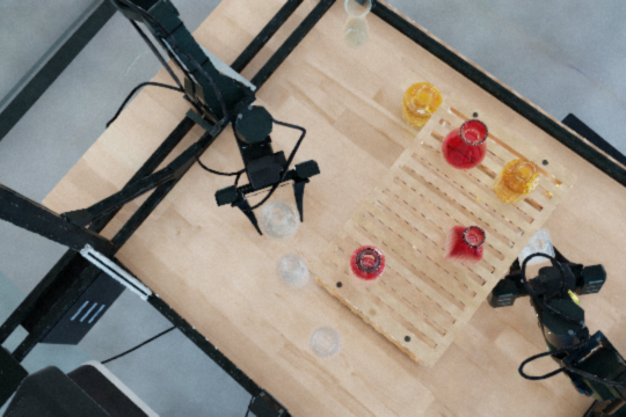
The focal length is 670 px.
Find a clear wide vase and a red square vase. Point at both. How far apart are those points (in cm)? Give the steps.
Clear wide vase: pixel (276, 225), depth ≈ 111.3 cm
Red square vase: pixel (464, 246), depth ≈ 101.3 cm
Difference across the image ≈ 28.3 cm
Depth difference = 111.3 - 101.3 = 10.0 cm
Straight-line distance = √(difference across the image² + depth difference²) = √(28.3² + 10.0²) = 30.0 cm
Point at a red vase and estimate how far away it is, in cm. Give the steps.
Location: (466, 156)
Edge pixels: (441, 144), (486, 144)
Apparent span = 486 - 441 = 45 px
Real span ≈ 6.9 cm
Depth = focal length × real span / apparent span = 670 × 6.9 / 45 = 102.7 cm
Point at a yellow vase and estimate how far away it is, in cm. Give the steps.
Location: (508, 189)
Edge pixels: (503, 166), (529, 193)
Apparent span = √((529 - 503)² + (193 - 166)²) = 37 px
Real span ≈ 5.6 cm
Depth = focal length × real span / apparent span = 670 × 5.6 / 37 = 101.4 cm
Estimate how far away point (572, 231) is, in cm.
123.9
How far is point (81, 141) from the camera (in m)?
2.215
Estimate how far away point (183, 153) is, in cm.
132.4
